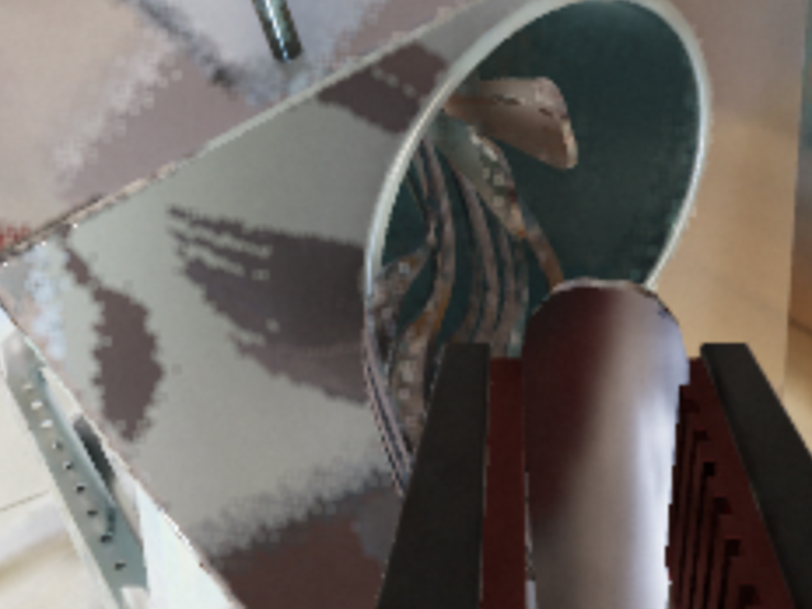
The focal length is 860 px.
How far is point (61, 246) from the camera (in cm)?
14.1
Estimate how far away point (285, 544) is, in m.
0.205
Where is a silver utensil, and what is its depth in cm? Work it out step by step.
Position in the image: (614, 400)
Edge pixels: (532, 547), (665, 547)
Size in pixels = 665 - 532 = 133 px
Physical size ≈ 1.3 cm
Depth = focal length · physical size / size in pixels = 860 · 1.3 / 133 = 8.4 cm
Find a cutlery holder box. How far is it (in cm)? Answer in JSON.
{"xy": [85, 166], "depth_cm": 15.0}
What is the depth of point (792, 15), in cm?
26.5
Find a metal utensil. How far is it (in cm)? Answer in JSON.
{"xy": [379, 397], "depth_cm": 15.8}
